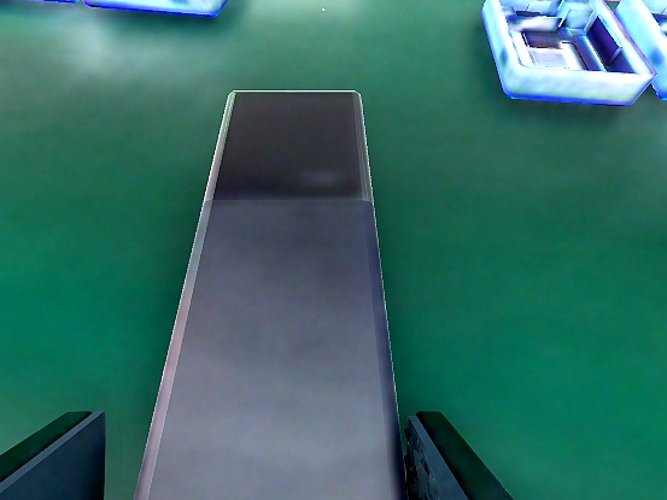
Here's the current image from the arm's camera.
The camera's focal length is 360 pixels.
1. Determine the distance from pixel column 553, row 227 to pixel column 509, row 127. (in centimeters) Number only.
6.8
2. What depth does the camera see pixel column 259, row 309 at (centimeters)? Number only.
8.8
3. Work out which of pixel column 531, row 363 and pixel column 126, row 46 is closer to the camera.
pixel column 531, row 363
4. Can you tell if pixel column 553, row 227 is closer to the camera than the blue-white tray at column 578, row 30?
yes
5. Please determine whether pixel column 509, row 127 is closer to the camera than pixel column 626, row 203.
no
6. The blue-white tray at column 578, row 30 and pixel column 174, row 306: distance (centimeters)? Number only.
31.7
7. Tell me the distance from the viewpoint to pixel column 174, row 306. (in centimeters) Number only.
13.3
